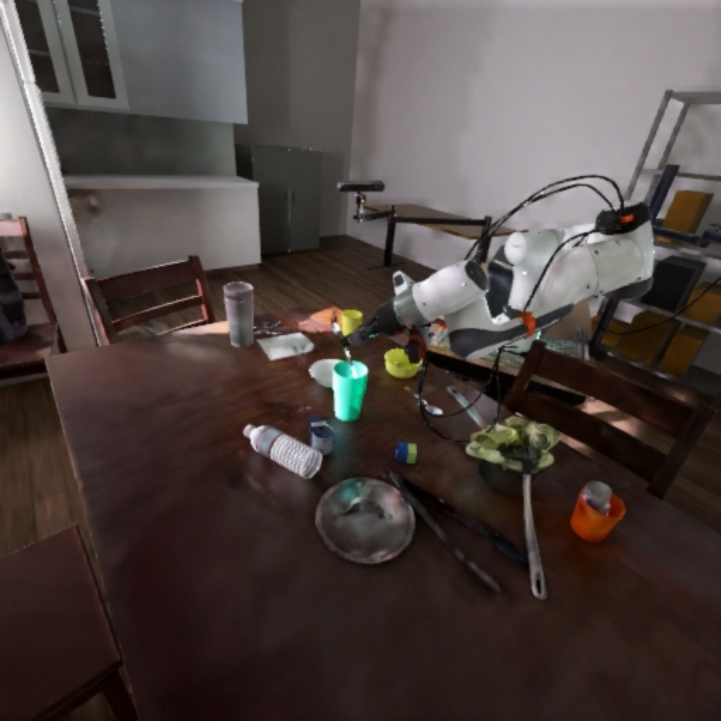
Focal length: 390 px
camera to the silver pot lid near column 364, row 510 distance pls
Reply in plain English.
Depth: 769 millimeters.

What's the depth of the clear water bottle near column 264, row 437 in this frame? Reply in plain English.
The clear water bottle near column 264, row 437 sits about 860 millimeters away.

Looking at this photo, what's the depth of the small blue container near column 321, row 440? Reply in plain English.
Roughly 881 millimeters.

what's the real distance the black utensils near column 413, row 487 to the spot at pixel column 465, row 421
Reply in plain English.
306 millimeters

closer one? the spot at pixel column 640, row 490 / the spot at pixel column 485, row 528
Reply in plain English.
The spot at pixel column 485, row 528 is nearer.

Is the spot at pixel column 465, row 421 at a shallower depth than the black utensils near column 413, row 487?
no

